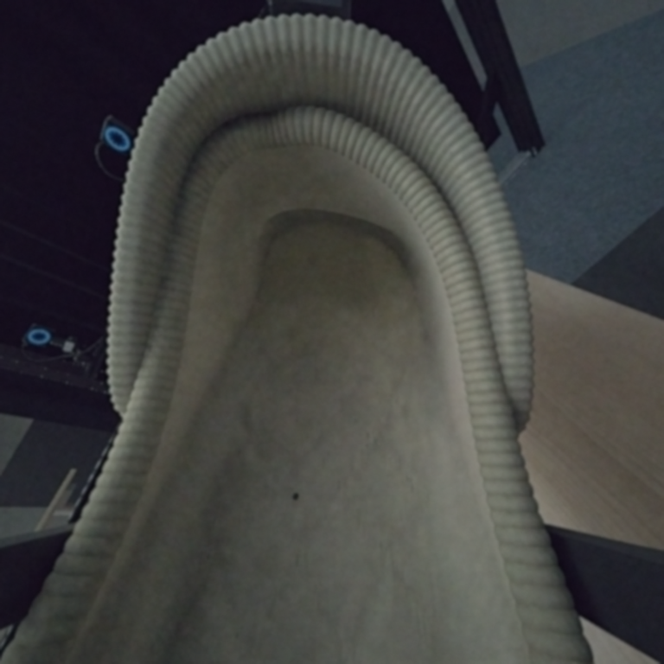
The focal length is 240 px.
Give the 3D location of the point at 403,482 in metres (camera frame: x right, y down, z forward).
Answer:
(0.018, 0.038, 0.061)

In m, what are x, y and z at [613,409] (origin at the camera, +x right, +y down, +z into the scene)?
(0.189, 0.052, 0.163)

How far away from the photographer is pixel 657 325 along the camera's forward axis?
165 millimetres

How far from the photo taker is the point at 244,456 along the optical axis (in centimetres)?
6.6

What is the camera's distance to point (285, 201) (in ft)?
0.325

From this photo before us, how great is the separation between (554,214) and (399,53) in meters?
1.204

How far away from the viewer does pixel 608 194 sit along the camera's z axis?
777 mm

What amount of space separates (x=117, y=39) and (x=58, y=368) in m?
1.264

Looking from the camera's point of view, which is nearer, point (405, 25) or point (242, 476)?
point (242, 476)

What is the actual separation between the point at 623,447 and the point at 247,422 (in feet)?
0.749

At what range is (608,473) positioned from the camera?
0.502 ft

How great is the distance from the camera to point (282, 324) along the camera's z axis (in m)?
0.115

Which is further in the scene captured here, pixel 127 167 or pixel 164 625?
pixel 127 167

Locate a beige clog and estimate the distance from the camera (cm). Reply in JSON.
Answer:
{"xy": [257, 211], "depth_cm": 9.6}

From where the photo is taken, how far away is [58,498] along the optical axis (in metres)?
1.066

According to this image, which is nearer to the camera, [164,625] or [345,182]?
[164,625]

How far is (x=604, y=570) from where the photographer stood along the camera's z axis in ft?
0.106

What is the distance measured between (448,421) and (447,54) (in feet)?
5.183
